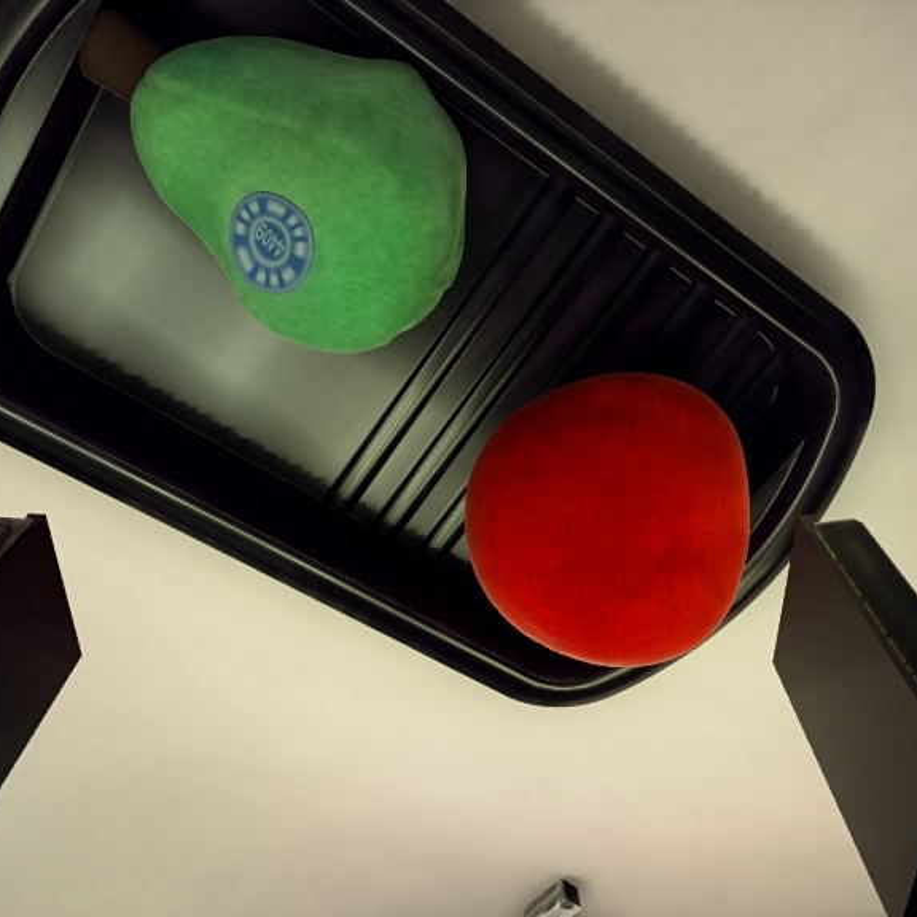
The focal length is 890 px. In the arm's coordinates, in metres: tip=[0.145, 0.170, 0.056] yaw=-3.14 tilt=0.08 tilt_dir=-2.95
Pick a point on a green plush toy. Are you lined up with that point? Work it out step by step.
Green plush toy: at (343, 263)
Going straight down, the gripper lands at: (413, 315)
Offset right in the picture ≈ -0.014 m
Offset up in the picture ≈ 0.015 m
Picture right, in the arm's axes = (cos(yaw), sin(yaw)) = (cos(-3.14), sin(-3.14)) = (-1.000, -0.002)
Picture up, in the arm's axes = (-sin(yaw), cos(yaw)) = (0.002, -1.000)
Move = offset right × picture right + offset up × picture up = -0.014 × (-1.000, -0.002) + 0.015 × (0.002, -1.000) = (0.014, -0.015) m
Target = tip + move = (0.145, 0.170) + (0.014, -0.015) = (0.159, 0.155) m
Length of the move = √(0.014² + (-0.015)²) = 0.021 m
Lined up (within 0.02 m)? 0.021 ≥ 0.02, so no
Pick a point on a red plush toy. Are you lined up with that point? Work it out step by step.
Red plush toy: at (585, 535)
Going straight down, the gripper lands at: (413, 315)
Offset right in the picture ≈ 0.038 m
Offset up in the picture ≈ -0.048 m
Picture right, in the arm's axes = (cos(yaw), sin(yaw)) = (cos(-3.14), sin(-3.14)) = (-1.000, -0.002)
Picture up, in the arm's axes = (-sin(yaw), cos(yaw)) = (0.002, -1.000)
Move = offset right × picture right + offset up × picture up = 0.038 × (-1.000, -0.002) + (-0.048) × (0.002, -1.000) = (-0.038, 0.048) m
Target = tip + move = (0.145, 0.170) + (-0.038, 0.048) = (0.107, 0.218) m
Length of the move = √((-0.038)² + 0.048²) = 0.061 m
Lined up (within 0.02 m)? 0.061 ≥ 0.02, so no
